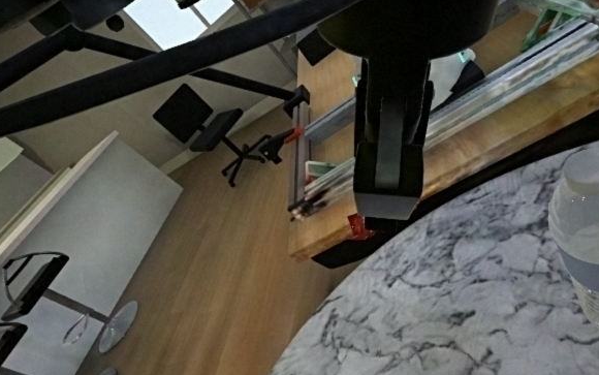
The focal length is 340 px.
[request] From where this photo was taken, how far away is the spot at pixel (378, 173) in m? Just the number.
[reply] 0.131
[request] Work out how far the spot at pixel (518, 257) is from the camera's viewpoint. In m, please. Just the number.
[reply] 0.370
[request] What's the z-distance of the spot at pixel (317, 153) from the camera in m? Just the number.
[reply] 0.734
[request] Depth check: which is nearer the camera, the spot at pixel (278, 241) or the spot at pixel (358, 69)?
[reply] spot at pixel (358, 69)
